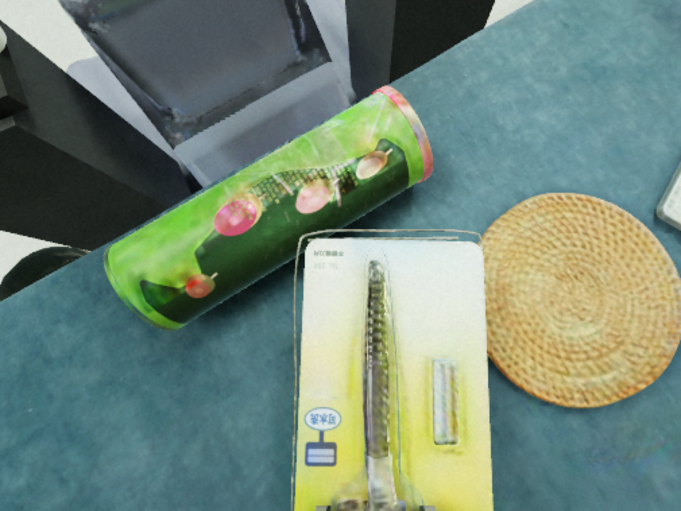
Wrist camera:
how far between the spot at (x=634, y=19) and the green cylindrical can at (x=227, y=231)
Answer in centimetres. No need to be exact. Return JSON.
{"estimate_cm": 39}
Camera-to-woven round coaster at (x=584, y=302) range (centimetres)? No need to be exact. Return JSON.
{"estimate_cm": 23}
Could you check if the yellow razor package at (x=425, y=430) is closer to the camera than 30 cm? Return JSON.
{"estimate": true}
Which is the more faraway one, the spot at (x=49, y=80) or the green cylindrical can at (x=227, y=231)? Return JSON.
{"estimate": "spot at (x=49, y=80)"}
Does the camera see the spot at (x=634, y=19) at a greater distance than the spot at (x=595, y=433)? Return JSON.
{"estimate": true}
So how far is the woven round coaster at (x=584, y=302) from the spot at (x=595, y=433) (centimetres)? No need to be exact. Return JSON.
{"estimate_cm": 9}
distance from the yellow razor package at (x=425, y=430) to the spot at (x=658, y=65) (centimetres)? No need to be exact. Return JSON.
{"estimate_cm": 36}
